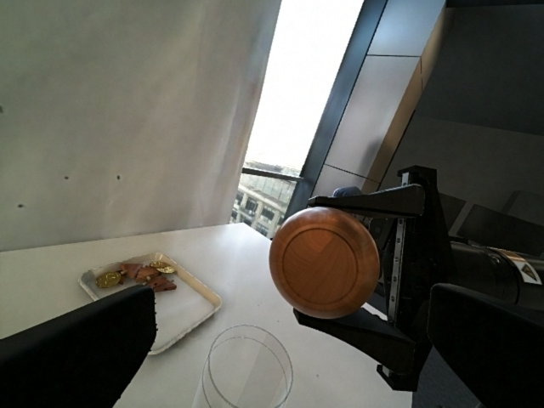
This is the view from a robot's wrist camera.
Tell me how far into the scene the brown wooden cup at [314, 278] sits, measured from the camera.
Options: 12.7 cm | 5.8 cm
12.7 cm
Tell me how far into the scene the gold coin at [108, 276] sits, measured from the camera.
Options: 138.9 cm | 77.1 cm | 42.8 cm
42.8 cm
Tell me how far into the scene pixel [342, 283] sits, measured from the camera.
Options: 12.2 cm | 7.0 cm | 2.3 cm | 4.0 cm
12.2 cm
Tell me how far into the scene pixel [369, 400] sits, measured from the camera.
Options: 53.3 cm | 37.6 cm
37.6 cm
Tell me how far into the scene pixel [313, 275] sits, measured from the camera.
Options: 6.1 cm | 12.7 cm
12.7 cm
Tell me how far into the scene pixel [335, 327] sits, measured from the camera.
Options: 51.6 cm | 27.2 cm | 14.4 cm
14.4 cm
